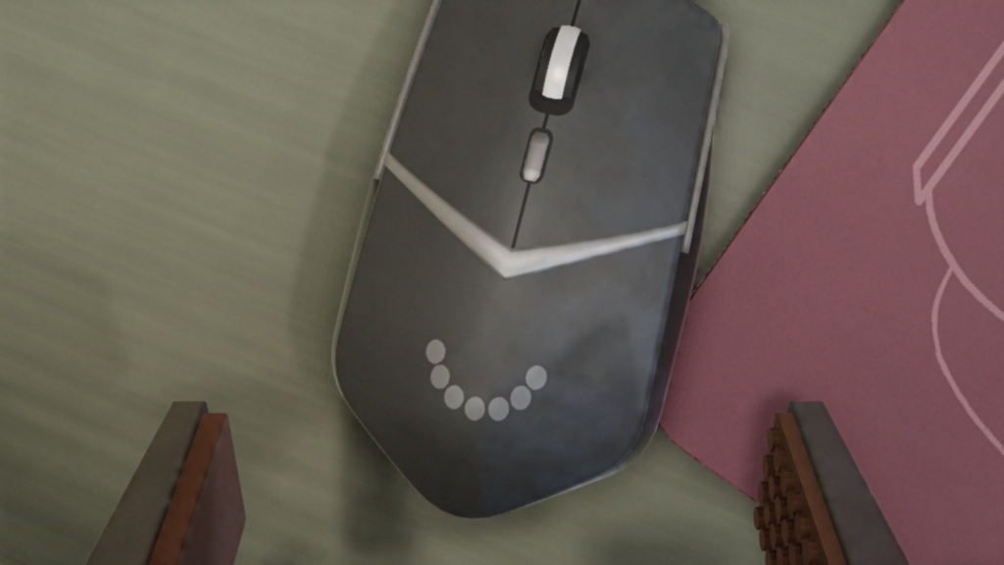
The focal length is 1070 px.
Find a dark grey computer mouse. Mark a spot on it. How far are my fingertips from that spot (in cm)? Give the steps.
Where the fingertips would meet: pixel (498, 416), depth ~ 15.7 cm
Dark grey computer mouse: pixel (516, 217), depth ~ 18.1 cm
Forward = object depth - fingertip depth = 18.1 - 15.7 = 2.4 cm
Right of the fingertips ~ 0.3 cm
Down from the fingertips ~ -3.1 cm
Distance = sqrt(forward**2 + right**2 + down**2) = sqrt(2.4**2 + 0.3**2 + (-3.1)**2) = 3.9 cm
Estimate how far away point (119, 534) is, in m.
0.12
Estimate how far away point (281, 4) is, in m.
0.22
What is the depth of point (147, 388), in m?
0.23
